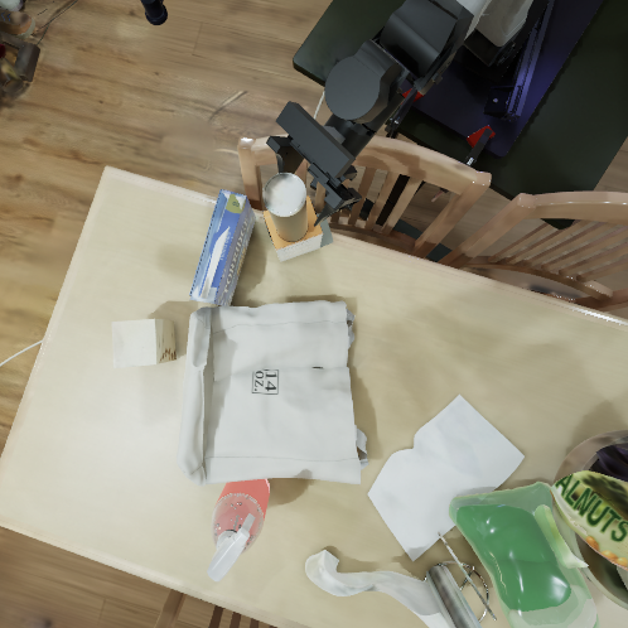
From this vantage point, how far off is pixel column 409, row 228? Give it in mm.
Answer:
The camera is 1486 millimetres from pixel column 409, row 228.
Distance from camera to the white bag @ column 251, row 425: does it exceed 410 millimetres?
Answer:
Yep
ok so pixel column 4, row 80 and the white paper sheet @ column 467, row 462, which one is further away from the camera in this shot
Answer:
The farther one is pixel column 4, row 80.
